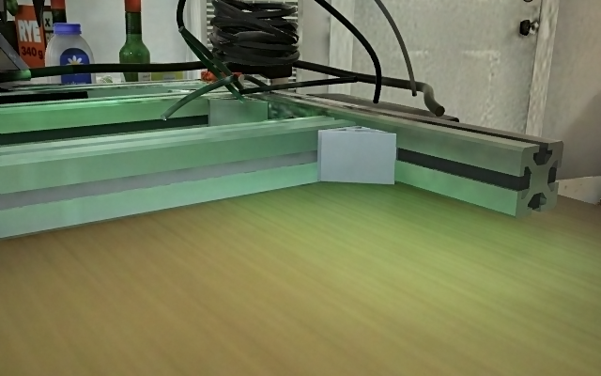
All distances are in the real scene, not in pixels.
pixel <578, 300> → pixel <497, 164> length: 0.100m.
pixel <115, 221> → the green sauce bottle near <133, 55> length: 0.679m.
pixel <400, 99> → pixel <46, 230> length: 2.319m.
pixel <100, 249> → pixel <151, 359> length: 0.107m.
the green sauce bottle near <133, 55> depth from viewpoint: 0.963m.
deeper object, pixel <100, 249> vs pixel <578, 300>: Pixel <100, 249>.
